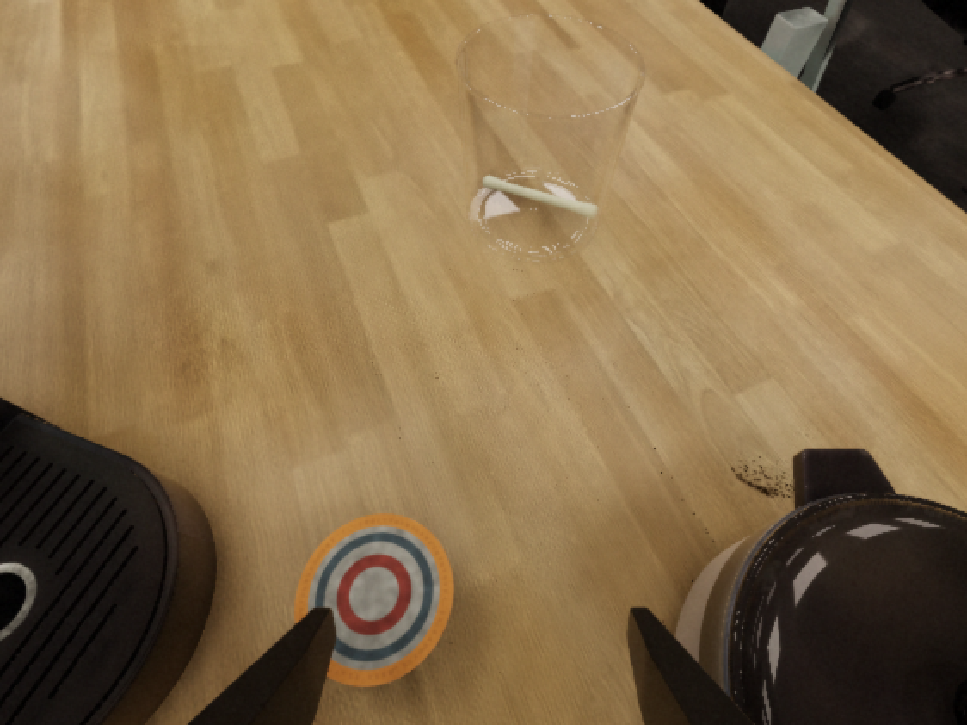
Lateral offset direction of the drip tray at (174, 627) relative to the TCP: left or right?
Left
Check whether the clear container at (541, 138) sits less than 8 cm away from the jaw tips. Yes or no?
No
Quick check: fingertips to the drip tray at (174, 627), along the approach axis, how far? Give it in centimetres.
3.9 cm
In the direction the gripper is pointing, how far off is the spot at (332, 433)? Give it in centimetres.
11.6 cm
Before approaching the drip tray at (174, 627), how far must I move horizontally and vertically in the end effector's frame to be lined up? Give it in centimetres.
11.0 cm to the left; 4.3 cm down
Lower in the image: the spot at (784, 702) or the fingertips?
The spot at (784, 702)
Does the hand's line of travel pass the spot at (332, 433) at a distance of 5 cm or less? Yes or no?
No
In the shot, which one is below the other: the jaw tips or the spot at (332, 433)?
The jaw tips
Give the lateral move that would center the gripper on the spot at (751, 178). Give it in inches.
6.9 in to the right
